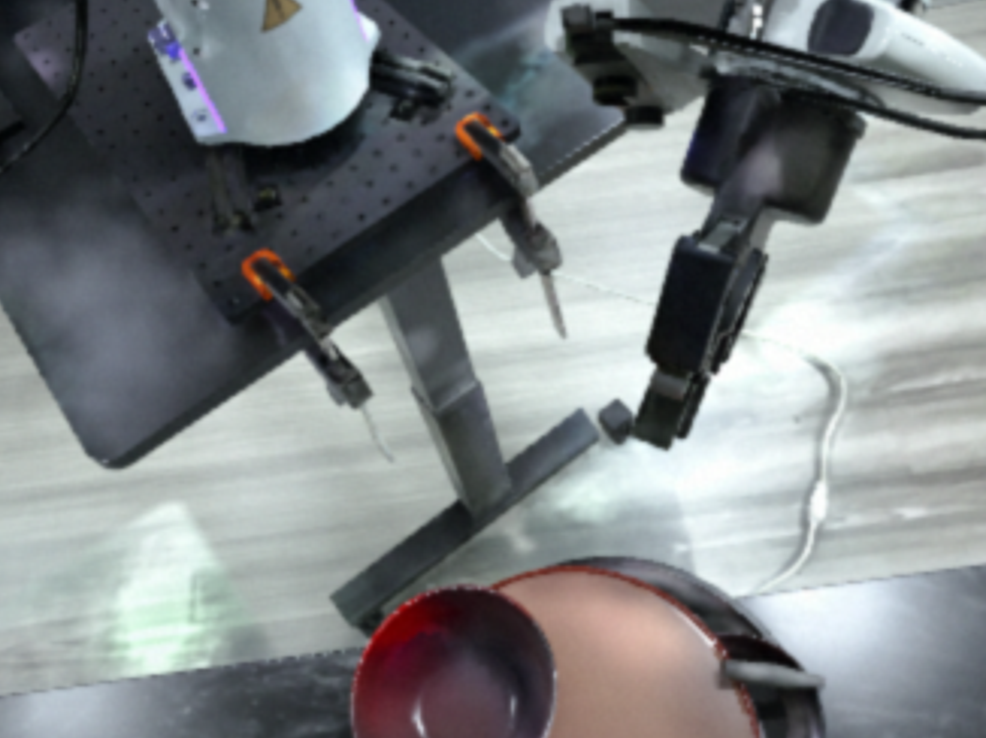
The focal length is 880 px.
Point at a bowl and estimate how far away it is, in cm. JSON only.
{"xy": [430, 679], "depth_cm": 48.6}
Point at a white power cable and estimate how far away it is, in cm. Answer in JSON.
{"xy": [812, 515], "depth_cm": 141.5}
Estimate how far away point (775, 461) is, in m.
1.487
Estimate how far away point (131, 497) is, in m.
1.568
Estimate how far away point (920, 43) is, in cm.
33.3
